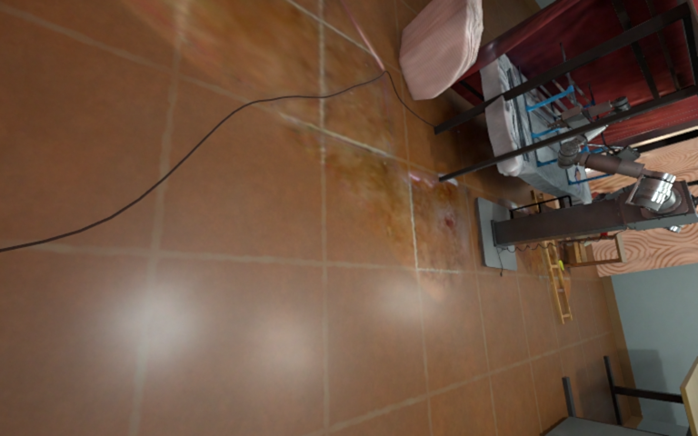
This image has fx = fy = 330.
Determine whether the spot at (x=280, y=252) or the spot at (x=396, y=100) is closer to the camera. The spot at (x=280, y=252)
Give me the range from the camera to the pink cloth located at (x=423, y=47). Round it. 187 cm
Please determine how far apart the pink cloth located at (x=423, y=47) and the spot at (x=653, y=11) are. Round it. 117 cm
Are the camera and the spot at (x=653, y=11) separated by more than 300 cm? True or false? False
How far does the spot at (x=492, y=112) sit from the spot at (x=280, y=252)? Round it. 142 cm
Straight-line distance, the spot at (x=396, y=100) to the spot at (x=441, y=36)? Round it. 40 cm
